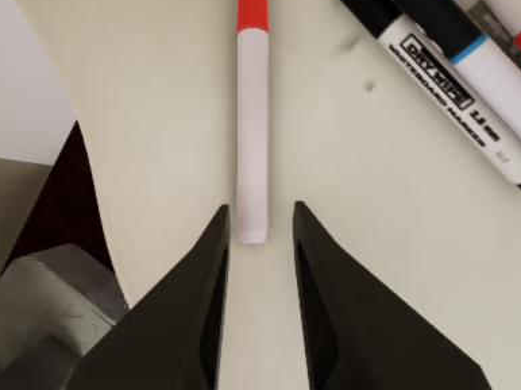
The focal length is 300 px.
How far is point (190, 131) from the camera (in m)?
0.153
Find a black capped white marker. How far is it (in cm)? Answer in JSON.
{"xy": [479, 116], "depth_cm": 13.8}
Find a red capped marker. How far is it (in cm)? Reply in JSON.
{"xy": [247, 185], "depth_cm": 13.7}
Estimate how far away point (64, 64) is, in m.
0.153
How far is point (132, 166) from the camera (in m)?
0.152
